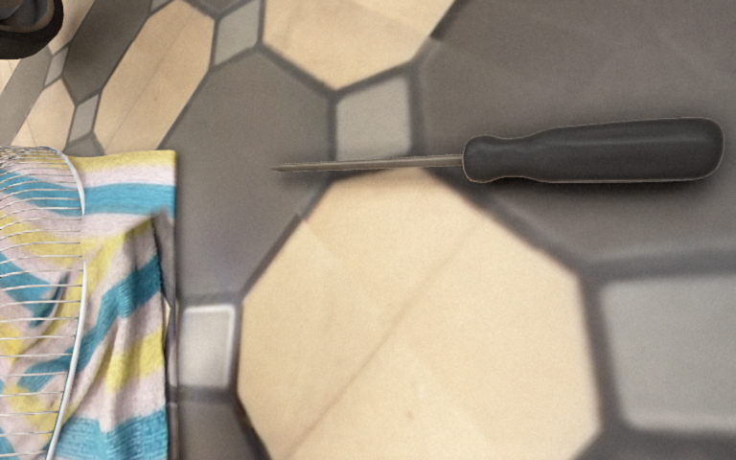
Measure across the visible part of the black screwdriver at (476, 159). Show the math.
Real size ≈ 16.8 cm
Opposite edges: (277, 171), (724, 146)
Size in pixels = √((724 − 277)² + (171 − 146)²) = 448 px
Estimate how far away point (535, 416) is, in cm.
12.0
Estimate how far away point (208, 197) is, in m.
0.234
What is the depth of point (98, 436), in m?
0.216
